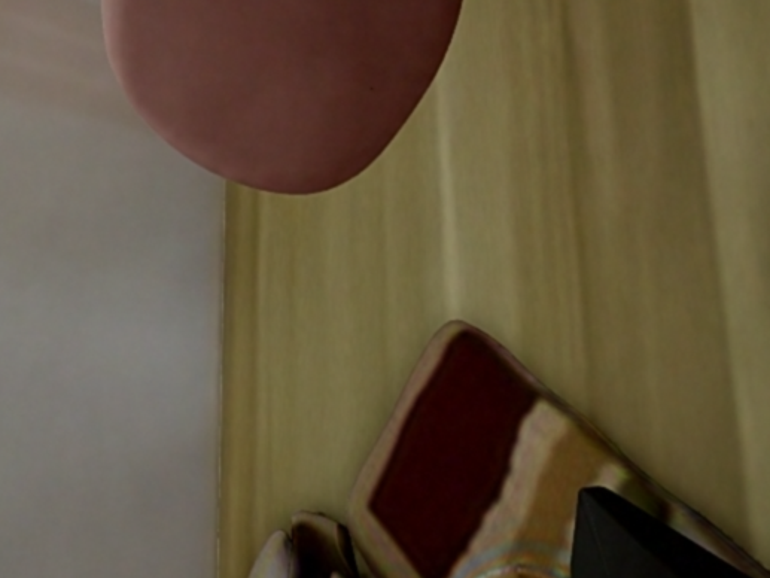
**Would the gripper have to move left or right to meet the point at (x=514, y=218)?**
right

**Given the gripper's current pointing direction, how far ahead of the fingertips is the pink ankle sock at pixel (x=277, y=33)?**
about 1.8 in

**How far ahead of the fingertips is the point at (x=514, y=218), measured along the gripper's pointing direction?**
about 6.4 in

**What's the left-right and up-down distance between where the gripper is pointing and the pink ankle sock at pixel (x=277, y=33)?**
right: 0.1 in and up: 2.1 in

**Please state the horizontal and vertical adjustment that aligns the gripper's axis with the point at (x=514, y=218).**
right: 3.2 in and down: 1.2 in

